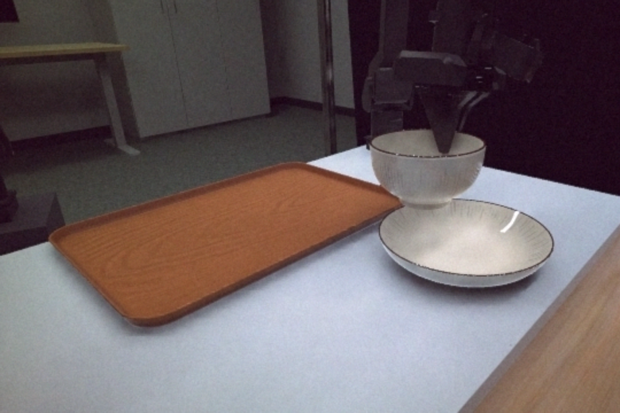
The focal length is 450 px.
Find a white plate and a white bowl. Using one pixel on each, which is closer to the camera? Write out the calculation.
White plate: at (505, 252), depth ≈ 47.5 cm
White bowl: at (428, 177), depth ≈ 40.9 cm
Compare the depths: 40.9 < 47.5
Closer: white bowl
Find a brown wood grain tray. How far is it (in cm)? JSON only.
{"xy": [156, 238], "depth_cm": 52.5}
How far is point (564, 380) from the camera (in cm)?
34.9
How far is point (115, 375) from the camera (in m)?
0.329
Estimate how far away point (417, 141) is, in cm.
51.0
